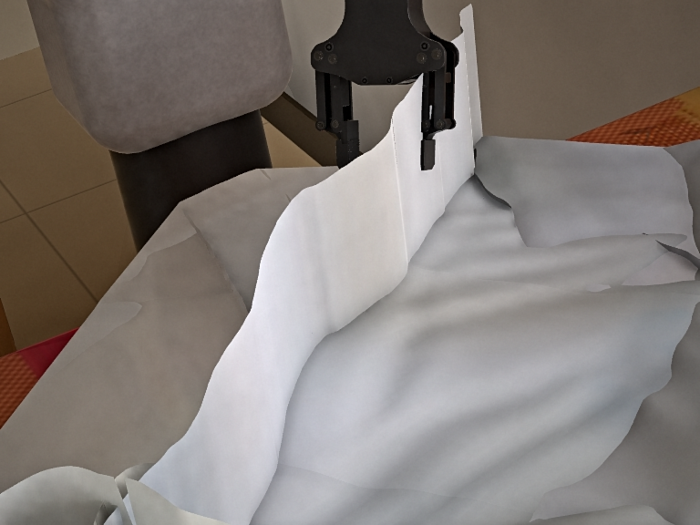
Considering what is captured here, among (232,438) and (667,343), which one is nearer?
(232,438)

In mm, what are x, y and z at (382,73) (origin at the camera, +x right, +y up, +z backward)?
(20, 116, -1215)

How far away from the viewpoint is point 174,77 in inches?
60.39

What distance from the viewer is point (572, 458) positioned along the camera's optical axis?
105.2cm

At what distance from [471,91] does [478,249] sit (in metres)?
0.154

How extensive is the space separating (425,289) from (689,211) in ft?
0.612

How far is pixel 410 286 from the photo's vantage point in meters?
1.185

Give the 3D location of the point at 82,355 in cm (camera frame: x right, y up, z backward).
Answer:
(-16.9, -5.8, -124.3)

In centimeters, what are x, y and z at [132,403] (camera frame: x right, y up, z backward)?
(-12.8, -8.3, -116.2)

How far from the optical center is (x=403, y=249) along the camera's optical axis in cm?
118.2

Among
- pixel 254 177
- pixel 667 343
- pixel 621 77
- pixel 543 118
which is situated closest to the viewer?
pixel 667 343

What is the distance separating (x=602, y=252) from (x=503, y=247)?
6.1cm

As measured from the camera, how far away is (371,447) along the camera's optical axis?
107.0 centimetres

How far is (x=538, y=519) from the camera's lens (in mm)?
1020

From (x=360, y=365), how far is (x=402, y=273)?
3.56 inches

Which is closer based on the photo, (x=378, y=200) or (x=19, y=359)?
(x=378, y=200)

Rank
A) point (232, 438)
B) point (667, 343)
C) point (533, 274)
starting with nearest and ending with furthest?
point (232, 438) → point (667, 343) → point (533, 274)

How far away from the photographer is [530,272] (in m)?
1.197

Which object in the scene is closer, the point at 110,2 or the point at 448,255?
the point at 448,255

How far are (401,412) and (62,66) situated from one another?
0.576 m

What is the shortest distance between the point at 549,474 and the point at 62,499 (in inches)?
10.98

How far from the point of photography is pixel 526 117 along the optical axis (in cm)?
270.8

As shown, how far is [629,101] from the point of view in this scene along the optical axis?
241.3 centimetres
